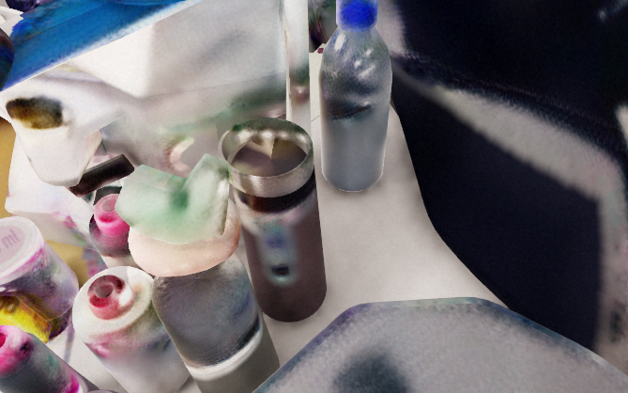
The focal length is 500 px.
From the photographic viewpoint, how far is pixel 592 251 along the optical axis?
38.8 cm

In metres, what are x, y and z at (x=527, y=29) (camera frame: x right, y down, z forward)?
(0.208, -0.163, 0.489)

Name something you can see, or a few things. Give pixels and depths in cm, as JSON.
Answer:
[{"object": "clear bottle", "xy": [354, 98], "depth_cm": 40.9}, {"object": "round lidded jar", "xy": [41, 289], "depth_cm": 39.8}]

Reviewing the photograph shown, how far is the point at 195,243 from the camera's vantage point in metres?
0.25

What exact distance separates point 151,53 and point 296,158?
0.358 feet

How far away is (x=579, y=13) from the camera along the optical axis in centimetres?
54.6

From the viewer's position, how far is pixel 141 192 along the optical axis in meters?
0.25

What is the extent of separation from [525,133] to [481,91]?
0.05m

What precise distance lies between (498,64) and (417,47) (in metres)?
0.10

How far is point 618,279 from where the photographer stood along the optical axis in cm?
37.7

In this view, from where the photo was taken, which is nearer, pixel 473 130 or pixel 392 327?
pixel 392 327

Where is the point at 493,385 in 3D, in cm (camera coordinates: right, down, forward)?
(6.1, 6.4, 17.3)

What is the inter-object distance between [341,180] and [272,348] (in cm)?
19.3

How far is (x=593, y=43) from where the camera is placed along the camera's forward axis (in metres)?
0.52

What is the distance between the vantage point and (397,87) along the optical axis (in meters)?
0.56

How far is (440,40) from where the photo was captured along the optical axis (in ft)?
1.56

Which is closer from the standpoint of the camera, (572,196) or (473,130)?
(572,196)

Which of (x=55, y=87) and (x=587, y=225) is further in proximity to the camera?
(x=587, y=225)
